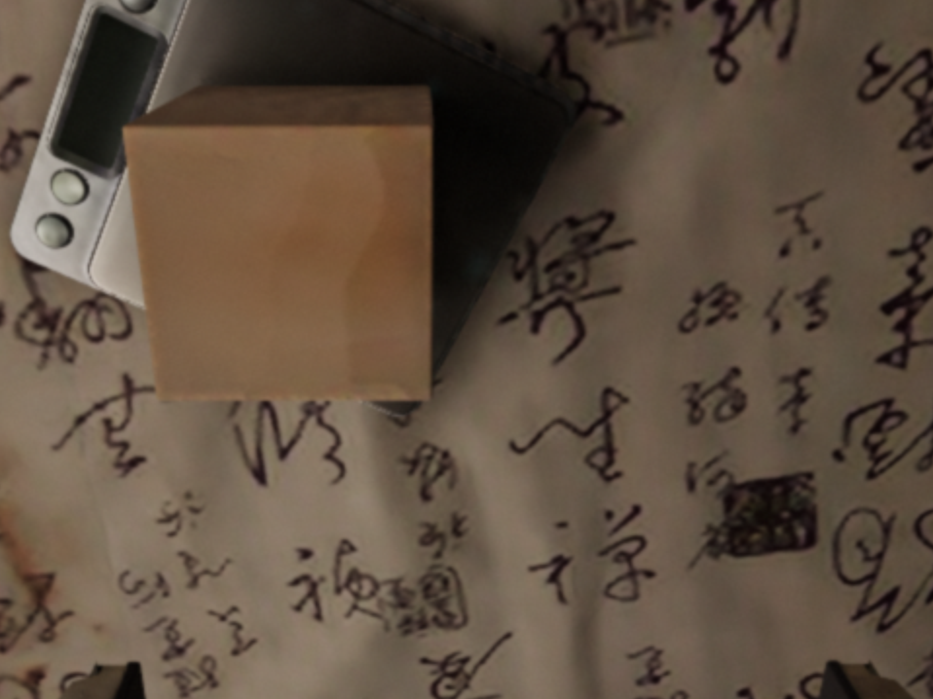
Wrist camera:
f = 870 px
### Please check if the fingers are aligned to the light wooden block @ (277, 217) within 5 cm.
no

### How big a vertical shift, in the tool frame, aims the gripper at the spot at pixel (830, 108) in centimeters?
up by 6.4 cm

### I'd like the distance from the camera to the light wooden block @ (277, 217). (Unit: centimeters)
17.1 cm

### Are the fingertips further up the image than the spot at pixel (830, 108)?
no

